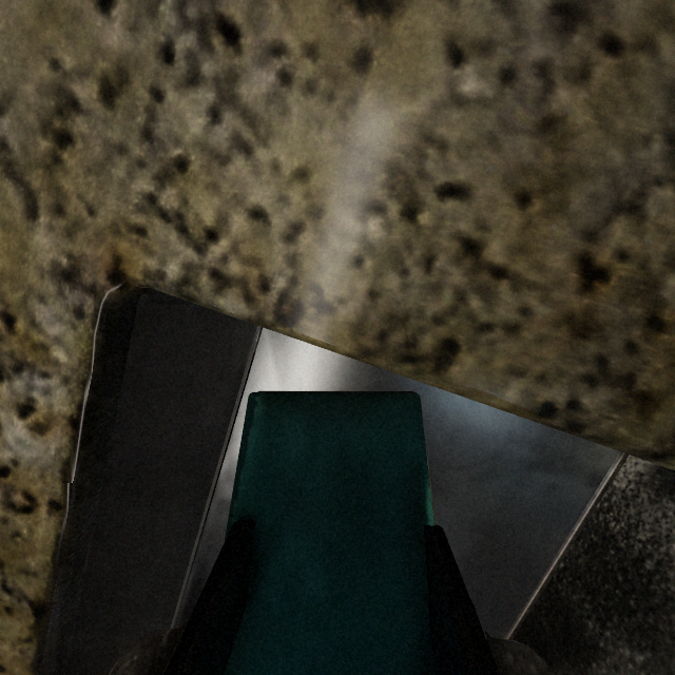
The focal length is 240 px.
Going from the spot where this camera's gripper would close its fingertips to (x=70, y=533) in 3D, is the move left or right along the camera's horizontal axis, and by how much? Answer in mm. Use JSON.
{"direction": "left", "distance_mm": 108}

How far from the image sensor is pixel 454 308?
0.073 m

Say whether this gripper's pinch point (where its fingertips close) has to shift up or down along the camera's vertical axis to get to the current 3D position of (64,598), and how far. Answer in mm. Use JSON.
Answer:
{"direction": "down", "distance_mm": 42}

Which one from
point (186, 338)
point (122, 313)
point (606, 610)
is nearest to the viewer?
point (122, 313)

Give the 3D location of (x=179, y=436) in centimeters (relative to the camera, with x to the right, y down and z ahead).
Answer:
(-10.2, 6.4, 15.3)

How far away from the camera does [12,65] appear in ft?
0.223

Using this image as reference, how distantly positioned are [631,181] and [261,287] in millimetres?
110

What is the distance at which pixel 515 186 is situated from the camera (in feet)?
0.219

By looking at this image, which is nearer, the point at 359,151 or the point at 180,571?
the point at 359,151

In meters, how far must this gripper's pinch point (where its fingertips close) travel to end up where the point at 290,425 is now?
0.043

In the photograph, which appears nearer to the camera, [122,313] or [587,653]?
[122,313]

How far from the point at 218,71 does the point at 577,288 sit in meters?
0.121

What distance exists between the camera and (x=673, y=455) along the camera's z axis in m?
0.077

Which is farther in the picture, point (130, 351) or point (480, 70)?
point (130, 351)

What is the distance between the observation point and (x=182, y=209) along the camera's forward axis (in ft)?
0.237

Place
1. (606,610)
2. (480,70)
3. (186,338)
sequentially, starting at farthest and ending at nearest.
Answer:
(606,610) → (186,338) → (480,70)

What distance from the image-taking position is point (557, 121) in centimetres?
6.4

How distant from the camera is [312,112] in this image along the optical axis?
2.61 inches

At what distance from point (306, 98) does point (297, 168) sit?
0.058 ft

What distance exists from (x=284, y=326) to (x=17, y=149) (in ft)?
0.317

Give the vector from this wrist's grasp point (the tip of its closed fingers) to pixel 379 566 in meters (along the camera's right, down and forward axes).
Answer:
(0.015, 0.001, -0.011)

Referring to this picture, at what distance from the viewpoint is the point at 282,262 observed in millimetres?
73

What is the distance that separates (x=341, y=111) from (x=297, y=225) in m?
0.033

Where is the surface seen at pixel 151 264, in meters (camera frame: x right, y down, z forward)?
(-0.060, -0.023, 0.075)

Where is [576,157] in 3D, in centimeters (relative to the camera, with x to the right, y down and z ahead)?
(6.6, -5.0, 6.5)

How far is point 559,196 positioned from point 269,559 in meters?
0.144

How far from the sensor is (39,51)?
0.220 ft
